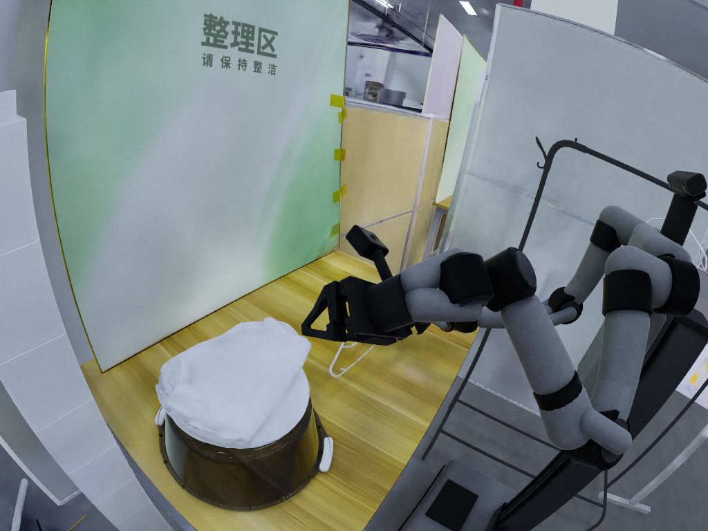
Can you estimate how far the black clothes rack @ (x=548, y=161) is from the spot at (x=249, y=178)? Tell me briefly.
About 984 millimeters, straight-line.
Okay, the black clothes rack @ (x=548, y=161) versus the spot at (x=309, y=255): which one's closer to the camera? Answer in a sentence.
The black clothes rack @ (x=548, y=161) is closer.
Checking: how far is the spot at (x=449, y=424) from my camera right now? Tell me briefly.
Around 1648 millimeters.
